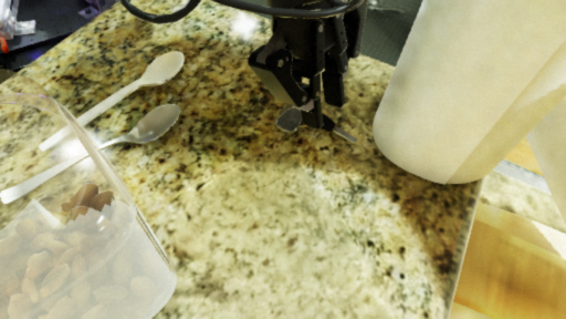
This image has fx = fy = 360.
What's the length of the vector from pixel (447, 236) to the white spoon seen at (171, 63)?
Answer: 34 cm
What's the length of the vector from pixel (559, 4) to the metal spoon seen at (148, 123)?
Answer: 34 cm
What's the length of the vector from pixel (531, 59) to pixel (290, 54)?
Answer: 16 cm
What's the length of the vector from pixel (245, 13) to pixel (213, 153)?
Answer: 23 cm
For my depth test, please say which of the white spoon seen at (171, 63) and pixel (213, 153) is the farther object.
Answer: the white spoon seen at (171, 63)
Could you check which is nearer to the camera, pixel (559, 4) or the metal spoon seen at (148, 123)?
Answer: pixel (559, 4)
